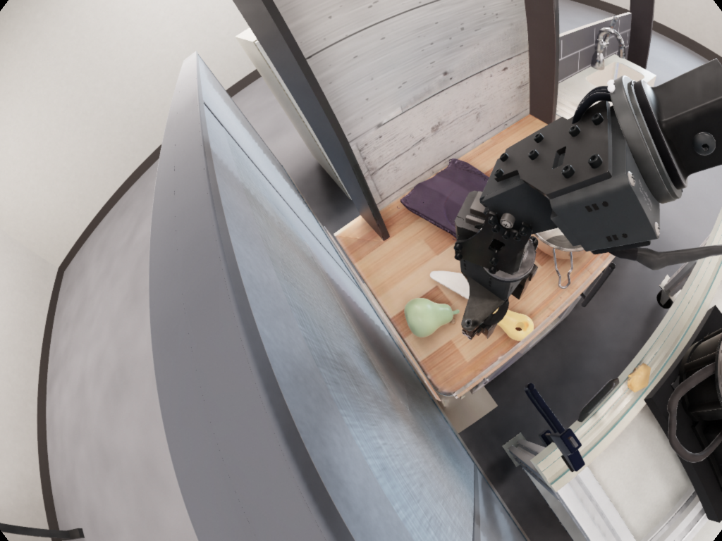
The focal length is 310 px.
distance camera the green pear at column 426, row 314 -> 284 mm.
Find the distance between point column 209, row 227 and the green pear at column 426, row 314. -> 206 mm.
For this image, determine the depth of point column 500, row 447. -> 623 mm.
Using depth, how far is point column 500, row 447 from point column 199, row 438? -> 770 mm.
Next: point column 523, row 527 or point column 199, row 438, which is closer to the camera? -> Point column 199, row 438.
how far point column 457, row 179 from point column 285, row 477 -> 382 mm.
Estimate the true distance between point column 523, row 527 and point column 560, row 491. -> 565 mm.
